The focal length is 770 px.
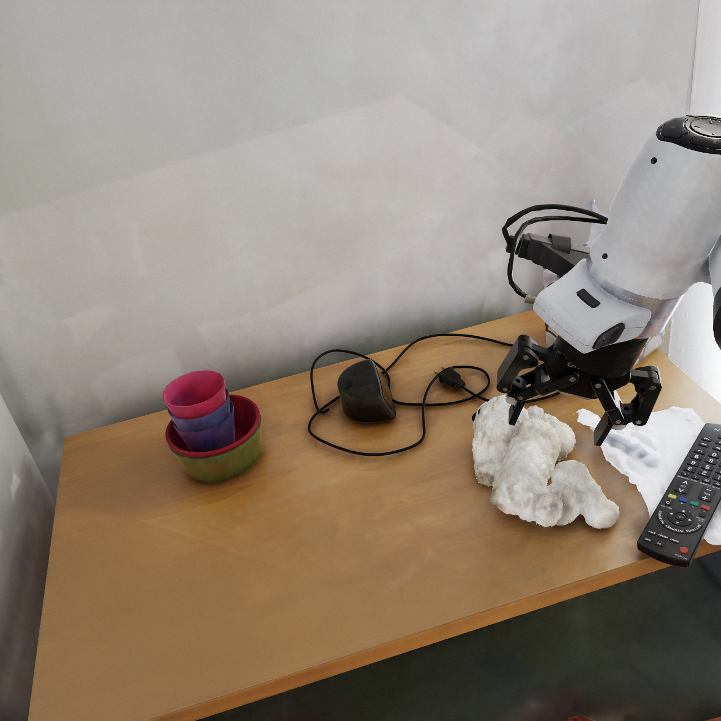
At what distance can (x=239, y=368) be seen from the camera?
110.7cm

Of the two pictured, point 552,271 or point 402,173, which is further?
point 402,173

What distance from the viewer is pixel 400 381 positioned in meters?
1.05

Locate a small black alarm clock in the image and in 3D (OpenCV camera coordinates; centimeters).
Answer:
(370,383), at (1.3, 3.0, 98.1)

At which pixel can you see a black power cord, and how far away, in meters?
(448, 378), 1.012 meters

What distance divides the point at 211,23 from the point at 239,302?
0.35 m

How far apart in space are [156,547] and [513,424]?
0.42 metres

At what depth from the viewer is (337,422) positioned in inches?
39.26

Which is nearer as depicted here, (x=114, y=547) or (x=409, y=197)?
(x=114, y=547)

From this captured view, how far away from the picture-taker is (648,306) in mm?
630

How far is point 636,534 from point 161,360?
25.84 inches

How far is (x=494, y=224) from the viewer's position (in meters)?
1.07

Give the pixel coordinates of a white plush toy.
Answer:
(516, 452)

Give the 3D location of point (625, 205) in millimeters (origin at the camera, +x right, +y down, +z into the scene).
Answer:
(208, -121, 600)

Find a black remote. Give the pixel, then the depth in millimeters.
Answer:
(697, 499), 765 millimeters

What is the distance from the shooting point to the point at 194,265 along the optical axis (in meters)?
1.00

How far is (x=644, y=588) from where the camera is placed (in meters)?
0.98

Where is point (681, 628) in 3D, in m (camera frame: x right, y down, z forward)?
(0.386, 0.323, 0.922)

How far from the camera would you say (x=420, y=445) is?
3.062 feet

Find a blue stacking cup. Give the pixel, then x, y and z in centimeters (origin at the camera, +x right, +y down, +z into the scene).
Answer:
(188,425), at (-20.2, 7.7, 90.3)

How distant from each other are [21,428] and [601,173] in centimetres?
88.8

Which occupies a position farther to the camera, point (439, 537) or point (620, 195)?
point (439, 537)
